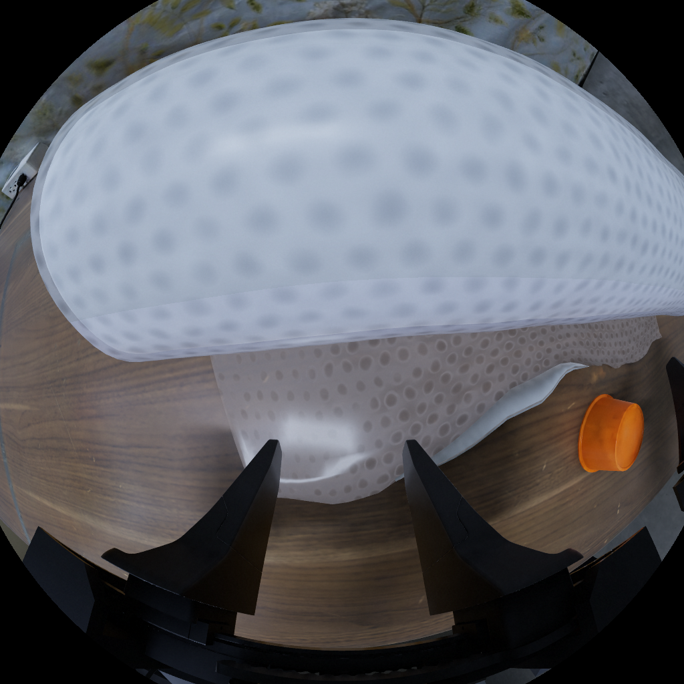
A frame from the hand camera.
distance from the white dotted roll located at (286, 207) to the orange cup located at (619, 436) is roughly 21.7 cm
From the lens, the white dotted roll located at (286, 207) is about 4.0 cm away.
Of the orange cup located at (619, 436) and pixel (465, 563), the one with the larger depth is the orange cup located at (619, 436).
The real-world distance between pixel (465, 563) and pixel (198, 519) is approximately 15.5 cm.
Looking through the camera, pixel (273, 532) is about 12.5 cm away.
